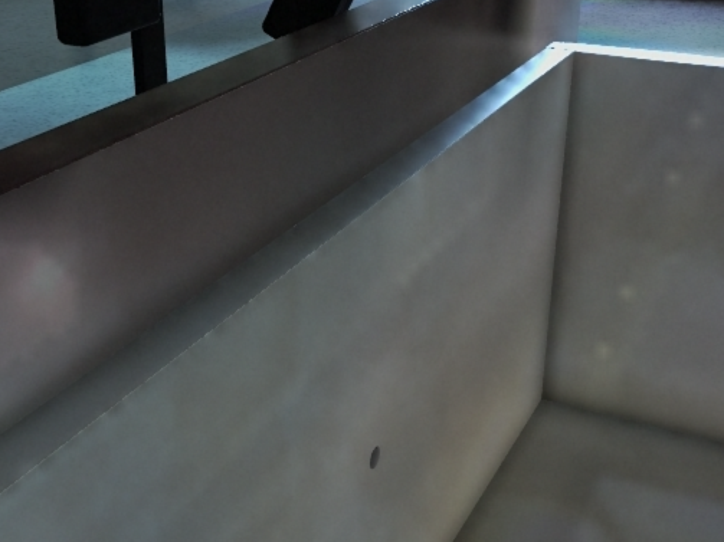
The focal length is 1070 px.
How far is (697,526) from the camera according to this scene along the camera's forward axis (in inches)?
18.98

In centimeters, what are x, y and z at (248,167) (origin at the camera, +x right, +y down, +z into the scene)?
(-2.9, -2.7, 27.4)

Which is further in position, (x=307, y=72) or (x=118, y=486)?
(x=307, y=72)

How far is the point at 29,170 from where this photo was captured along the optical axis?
0.205m

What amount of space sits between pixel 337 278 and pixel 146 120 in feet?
0.285

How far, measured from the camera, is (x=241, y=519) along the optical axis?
27.7cm

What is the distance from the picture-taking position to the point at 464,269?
1.347ft

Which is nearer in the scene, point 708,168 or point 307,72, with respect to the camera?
point 307,72

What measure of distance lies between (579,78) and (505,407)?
159 millimetres

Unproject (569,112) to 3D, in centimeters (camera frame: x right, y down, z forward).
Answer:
(9.9, -7.6, 51.3)

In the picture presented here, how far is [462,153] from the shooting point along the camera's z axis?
0.383m

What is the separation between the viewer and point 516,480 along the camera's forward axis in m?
0.512

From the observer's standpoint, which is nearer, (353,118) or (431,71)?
(353,118)

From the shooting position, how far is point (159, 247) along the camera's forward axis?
244mm

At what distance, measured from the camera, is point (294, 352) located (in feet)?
0.942

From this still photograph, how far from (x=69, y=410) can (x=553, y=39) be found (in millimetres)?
367

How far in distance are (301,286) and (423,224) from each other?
87 mm

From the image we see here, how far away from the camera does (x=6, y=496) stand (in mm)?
190

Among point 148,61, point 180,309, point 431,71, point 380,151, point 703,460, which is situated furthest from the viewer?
point 703,460

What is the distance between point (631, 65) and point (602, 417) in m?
0.185

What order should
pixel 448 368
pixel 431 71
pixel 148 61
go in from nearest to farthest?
pixel 431 71 < pixel 448 368 < pixel 148 61

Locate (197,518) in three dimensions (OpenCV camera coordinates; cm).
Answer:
(-3.9, 5.9, 25.6)

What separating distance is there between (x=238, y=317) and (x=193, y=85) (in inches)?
2.30
